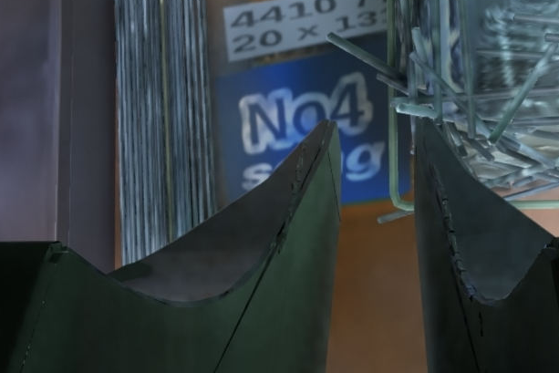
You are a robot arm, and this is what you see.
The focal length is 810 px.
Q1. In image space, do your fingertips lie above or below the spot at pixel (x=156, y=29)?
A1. below

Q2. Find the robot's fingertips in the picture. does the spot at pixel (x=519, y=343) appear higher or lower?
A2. lower

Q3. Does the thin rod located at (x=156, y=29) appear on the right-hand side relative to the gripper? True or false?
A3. false

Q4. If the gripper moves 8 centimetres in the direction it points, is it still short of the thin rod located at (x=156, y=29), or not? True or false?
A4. true

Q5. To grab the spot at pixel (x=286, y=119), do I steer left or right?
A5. left

